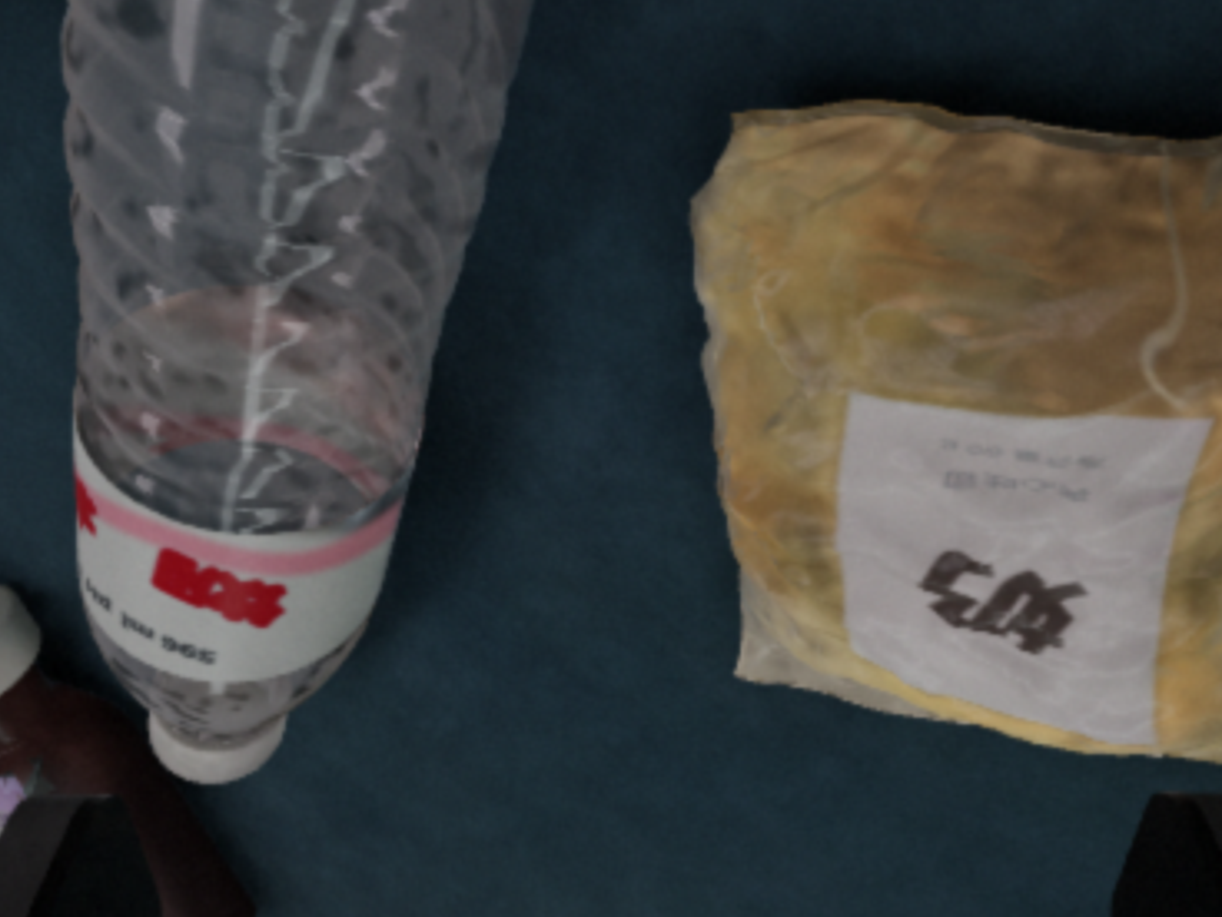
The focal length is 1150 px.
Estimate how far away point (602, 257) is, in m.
0.206
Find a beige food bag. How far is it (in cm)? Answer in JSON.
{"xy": [961, 493], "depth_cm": 15.5}
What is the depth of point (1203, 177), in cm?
14.8
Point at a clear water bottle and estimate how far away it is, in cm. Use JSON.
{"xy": [273, 58], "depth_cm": 13.2}
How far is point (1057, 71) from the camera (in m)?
0.161
